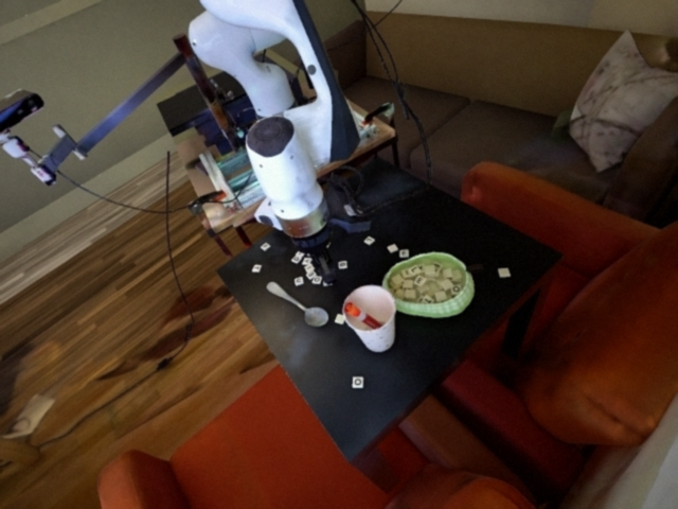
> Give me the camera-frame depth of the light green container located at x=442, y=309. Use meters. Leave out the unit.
0.63
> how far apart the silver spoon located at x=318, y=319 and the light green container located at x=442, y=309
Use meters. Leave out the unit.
0.25
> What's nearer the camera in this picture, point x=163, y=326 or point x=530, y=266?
point x=530, y=266
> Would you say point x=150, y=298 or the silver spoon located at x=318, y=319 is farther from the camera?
point x=150, y=298
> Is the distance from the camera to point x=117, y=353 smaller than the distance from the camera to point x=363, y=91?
yep
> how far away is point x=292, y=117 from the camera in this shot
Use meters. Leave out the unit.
0.56
